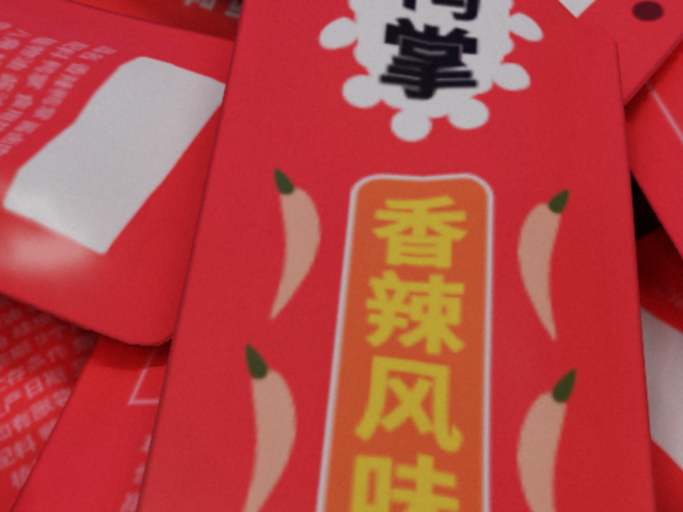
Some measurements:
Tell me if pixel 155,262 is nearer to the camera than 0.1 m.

no

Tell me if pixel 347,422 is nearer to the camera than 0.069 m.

no

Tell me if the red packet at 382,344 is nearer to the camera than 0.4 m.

yes

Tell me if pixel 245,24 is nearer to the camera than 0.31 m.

yes

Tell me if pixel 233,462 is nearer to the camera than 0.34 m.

yes

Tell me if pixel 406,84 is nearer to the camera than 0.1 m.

no

